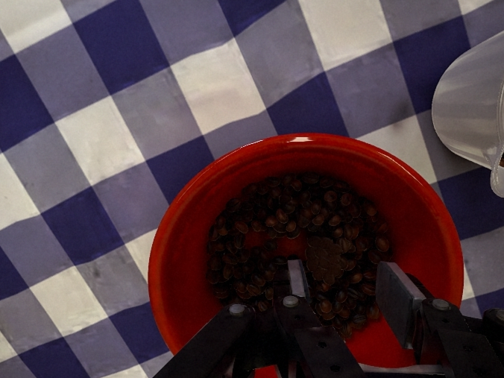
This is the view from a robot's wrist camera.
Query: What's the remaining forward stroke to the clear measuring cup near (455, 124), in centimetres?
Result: That'd be 2.6 centimetres.
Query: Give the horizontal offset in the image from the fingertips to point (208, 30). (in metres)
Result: My estimate is 0.069 metres left.
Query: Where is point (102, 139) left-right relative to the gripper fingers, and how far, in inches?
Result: Close to 5.4 inches left.
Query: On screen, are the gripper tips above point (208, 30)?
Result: No.
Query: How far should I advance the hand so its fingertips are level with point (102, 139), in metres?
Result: Roughly 0.067 metres ahead of the tips.
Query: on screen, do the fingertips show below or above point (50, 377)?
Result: In the 2D image, the fingertips are above point (50, 377).
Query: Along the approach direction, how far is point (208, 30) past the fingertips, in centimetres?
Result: Point (208, 30) is 6.7 centimetres ahead.
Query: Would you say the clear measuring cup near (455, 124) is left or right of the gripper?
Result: Should be right.
